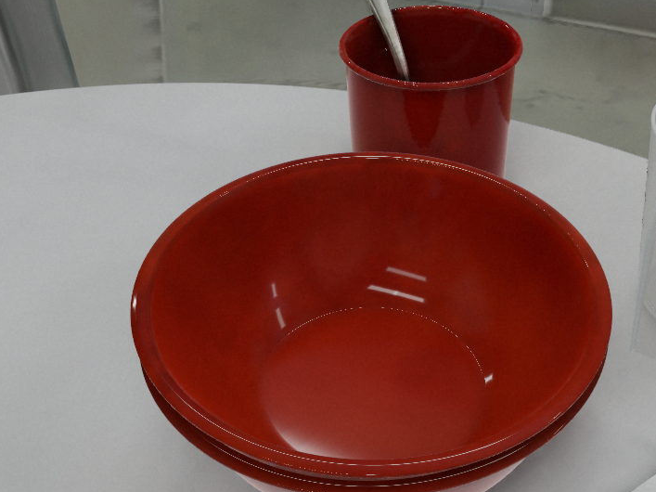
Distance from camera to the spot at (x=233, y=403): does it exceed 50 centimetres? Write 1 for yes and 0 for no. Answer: 0
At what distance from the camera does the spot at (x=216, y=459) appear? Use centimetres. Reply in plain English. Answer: The spot at (x=216, y=459) sits about 25.4 centimetres away.
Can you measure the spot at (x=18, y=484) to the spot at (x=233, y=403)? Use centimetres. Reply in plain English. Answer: Around 8.6 centimetres, point to point.
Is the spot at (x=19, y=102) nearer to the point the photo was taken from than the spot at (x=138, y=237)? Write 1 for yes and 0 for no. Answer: 0
